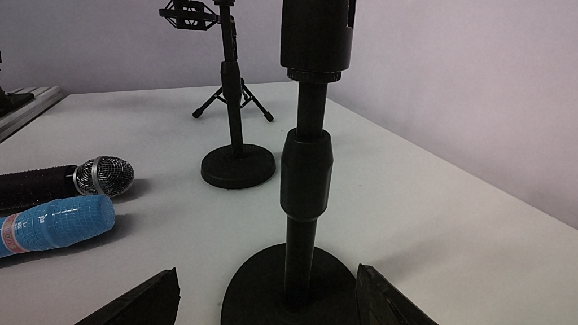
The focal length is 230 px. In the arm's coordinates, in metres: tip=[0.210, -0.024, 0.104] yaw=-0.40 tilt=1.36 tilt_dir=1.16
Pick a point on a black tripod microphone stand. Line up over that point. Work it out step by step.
Black tripod microphone stand: at (198, 14)
Where the gripper would land: below the picture
Offset right in the picture ~ -0.141 m
Offset up in the picture ~ 0.397 m
Picture right, in the arm's axes = (cos(yaw), sin(yaw)) = (cos(-0.40), sin(-0.40)) = (0.921, -0.389)
Picture up, in the arm's axes = (-sin(yaw), cos(yaw)) = (0.389, 0.921)
Move = offset right * picture right + offset up * picture up = -0.141 * (0.921, -0.389) + 0.397 * (0.389, 0.921) = (0.025, 0.420) m
Goal = tip + move = (0.210, -0.024) + (0.025, 0.420) = (0.235, 0.396) m
Length of the move = sqrt(0.025**2 + 0.420**2) = 0.421 m
Lined up before moving (within 0.02 m)? 0.421 >= 0.02, so no
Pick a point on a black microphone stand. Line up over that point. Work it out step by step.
Black microphone stand: at (231, 172)
Where the gripper would land: below the picture
Offset right in the picture ~ -0.067 m
Offset up in the picture ~ 0.210 m
Picture right, in the arm's axes = (cos(yaw), sin(yaw)) = (cos(-0.40), sin(-0.40)) = (0.921, -0.389)
Picture up, in the arm's axes = (-sin(yaw), cos(yaw)) = (0.389, 0.921)
Move = offset right * picture right + offset up * picture up = -0.067 * (0.921, -0.389) + 0.210 * (0.389, 0.921) = (0.020, 0.219) m
Goal = tip + move = (0.210, -0.024) + (0.020, 0.219) = (0.230, 0.195) m
Length of the move = sqrt(0.020**2 + 0.219**2) = 0.220 m
Lined up before moving (within 0.02 m)? 0.220 >= 0.02, so no
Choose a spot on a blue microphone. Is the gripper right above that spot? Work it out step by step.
Blue microphone: at (61, 223)
Where the gripper would land: below the picture
Offset right in the picture ~ -0.191 m
Offset up in the picture ~ 0.096 m
Picture right, in the arm's axes = (cos(yaw), sin(yaw)) = (cos(-0.40), sin(-0.40)) = (0.921, -0.389)
Picture up, in the arm's axes = (-sin(yaw), cos(yaw)) = (0.389, 0.921)
Move = offset right * picture right + offset up * picture up = -0.191 * (0.921, -0.389) + 0.096 * (0.389, 0.921) = (-0.139, 0.163) m
Goal = tip + move = (0.210, -0.024) + (-0.139, 0.163) = (0.071, 0.139) m
Length of the move = sqrt((-0.139)**2 + 0.163**2) = 0.214 m
Lined up (within 0.02 m)? 0.214 >= 0.02, so no
